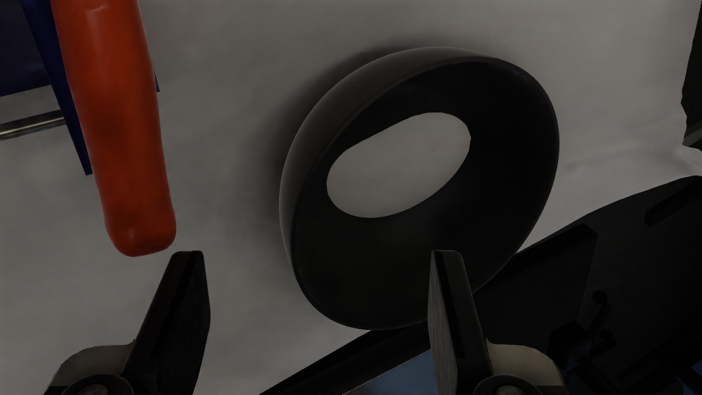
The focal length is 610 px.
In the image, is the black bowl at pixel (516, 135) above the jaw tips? Yes.
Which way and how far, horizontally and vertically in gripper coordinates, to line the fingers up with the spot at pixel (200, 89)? The sideways and vertical offset from the gripper's axis to the spot at pixel (200, 89) is 6.7 centimetres to the left and 1.9 centimetres down.
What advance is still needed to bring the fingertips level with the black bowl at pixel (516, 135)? Depth-wise, along the approach, the black bowl at pixel (516, 135) lies in front of the fingers by 22.6 centimetres.
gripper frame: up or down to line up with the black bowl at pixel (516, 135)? In gripper coordinates, pointing straight at the black bowl at pixel (516, 135) requires the gripper to move down.
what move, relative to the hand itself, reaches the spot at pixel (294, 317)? The TCP reaches the spot at pixel (294, 317) after a tool-frame translation of 3.2 centimetres to the left, 20.0 centimetres down and 20.8 centimetres forward.
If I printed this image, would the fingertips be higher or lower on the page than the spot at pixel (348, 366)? The fingertips are higher in the image.
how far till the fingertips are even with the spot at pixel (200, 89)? Along the gripper's pointing direction, the spot at pixel (200, 89) lies ahead of the fingertips by 17.2 centimetres.
